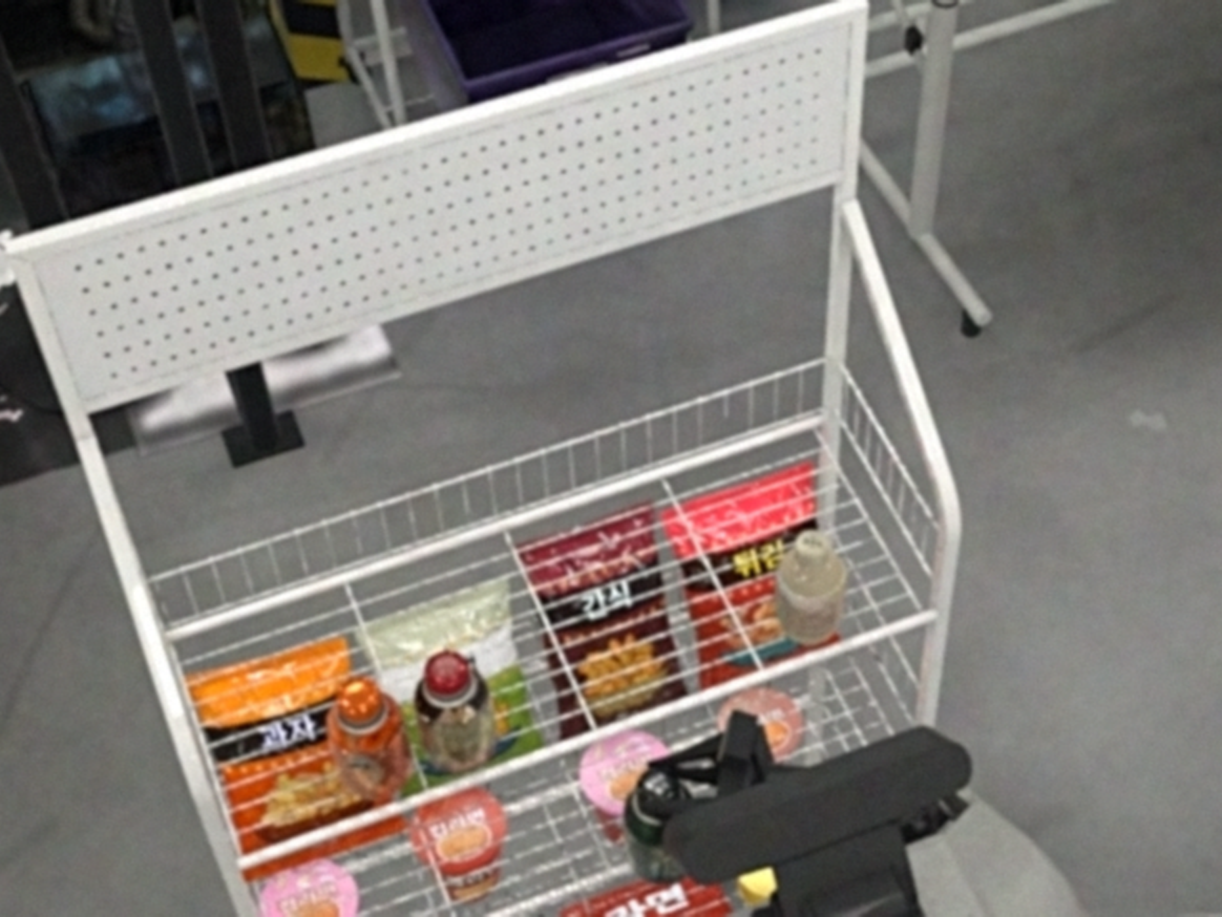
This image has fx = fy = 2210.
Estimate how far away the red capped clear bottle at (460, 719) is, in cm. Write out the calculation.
Physical size ≈ 6.7 cm
Edges: (418, 729), (494, 712)
Size in the image = √((494 − 418)² + (729 − 712)²) = 78 px
Depth = focal length × physical size / size in the image = 2210 × 6.7 / 78 = 189.8 cm
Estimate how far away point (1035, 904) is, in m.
1.75
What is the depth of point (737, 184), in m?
1.88
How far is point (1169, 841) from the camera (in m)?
2.87
